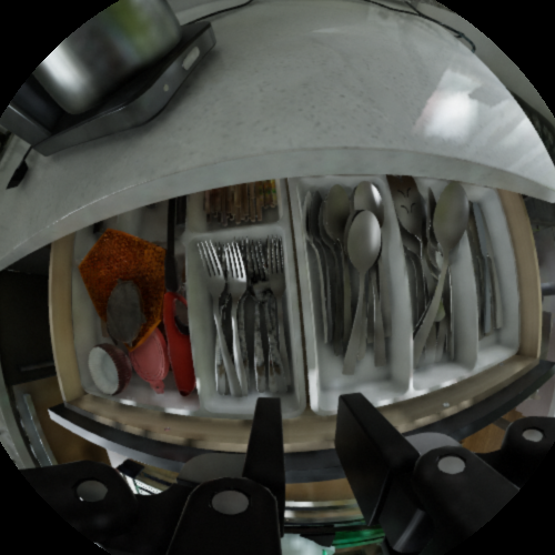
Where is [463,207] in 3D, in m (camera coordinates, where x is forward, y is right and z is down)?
(0.215, 0.252, -0.096)

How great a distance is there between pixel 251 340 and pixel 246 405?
8.5cm

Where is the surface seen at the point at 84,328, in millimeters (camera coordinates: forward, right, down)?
(272, -331, 86)

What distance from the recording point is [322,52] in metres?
0.143

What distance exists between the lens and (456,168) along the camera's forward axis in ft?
0.433

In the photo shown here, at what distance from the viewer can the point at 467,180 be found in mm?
147

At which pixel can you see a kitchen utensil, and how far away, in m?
[173,330], 0.242 m

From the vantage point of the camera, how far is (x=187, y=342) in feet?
0.802

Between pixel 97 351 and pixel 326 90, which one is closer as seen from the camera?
pixel 326 90

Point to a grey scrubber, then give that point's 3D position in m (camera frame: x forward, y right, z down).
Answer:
(122, 310), at (0.256, -0.218, 0.046)

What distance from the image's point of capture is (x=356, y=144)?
125 millimetres

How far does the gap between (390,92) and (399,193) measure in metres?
0.130

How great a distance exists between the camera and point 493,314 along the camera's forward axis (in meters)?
0.243

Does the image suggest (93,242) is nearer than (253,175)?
No

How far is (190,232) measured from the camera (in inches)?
9.71

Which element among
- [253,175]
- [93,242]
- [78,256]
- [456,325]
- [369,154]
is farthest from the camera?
[93,242]

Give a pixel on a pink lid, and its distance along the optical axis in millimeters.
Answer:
(154, 363), 256 millimeters

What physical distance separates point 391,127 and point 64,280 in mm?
466

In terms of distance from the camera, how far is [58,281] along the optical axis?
0.229 meters

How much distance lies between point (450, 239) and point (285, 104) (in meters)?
0.261

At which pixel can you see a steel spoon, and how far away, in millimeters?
[362,231], 238 millimeters
